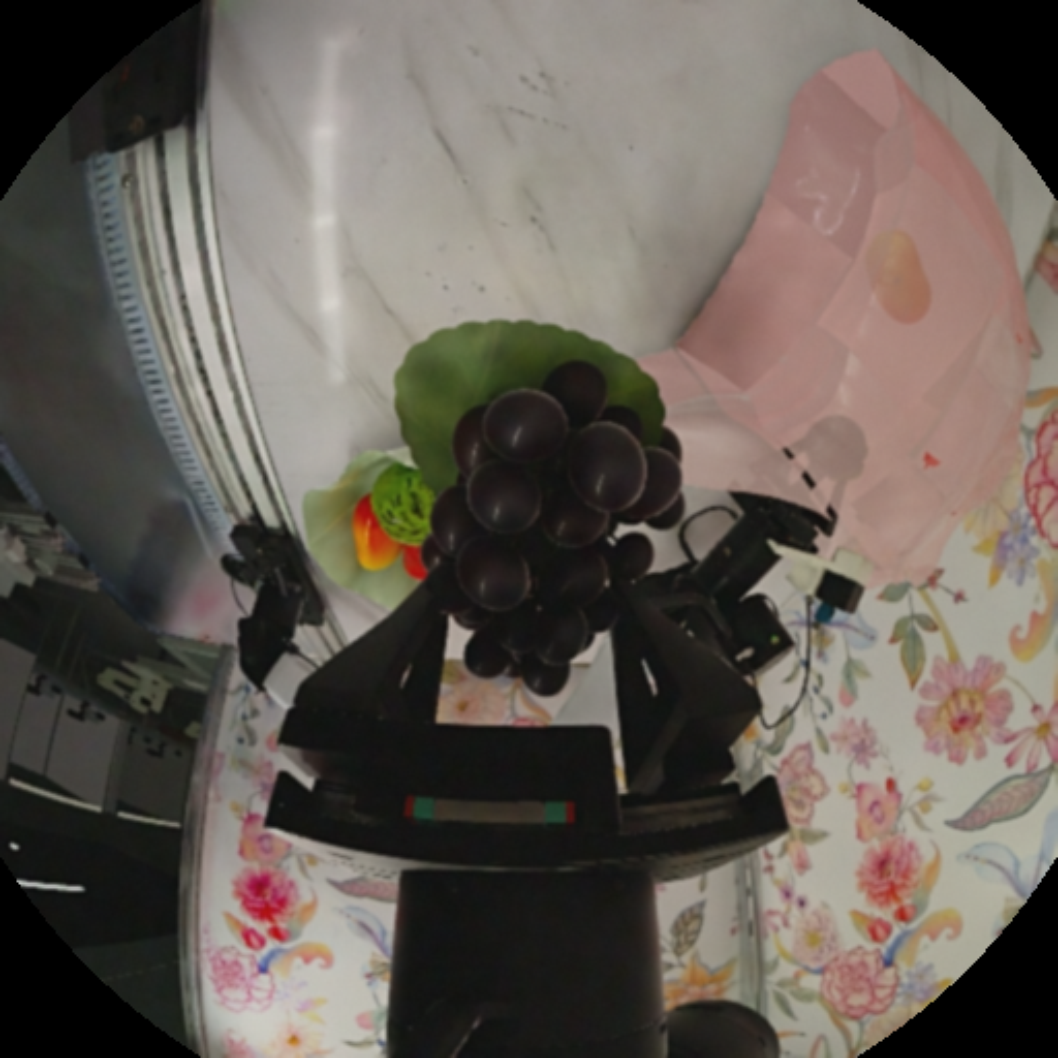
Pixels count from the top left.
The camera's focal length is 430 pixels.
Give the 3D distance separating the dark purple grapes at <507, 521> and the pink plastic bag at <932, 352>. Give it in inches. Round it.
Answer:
9 in.
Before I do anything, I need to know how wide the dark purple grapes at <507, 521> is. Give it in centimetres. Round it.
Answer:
7 cm.
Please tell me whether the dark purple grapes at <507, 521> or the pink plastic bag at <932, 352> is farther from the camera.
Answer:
The pink plastic bag.
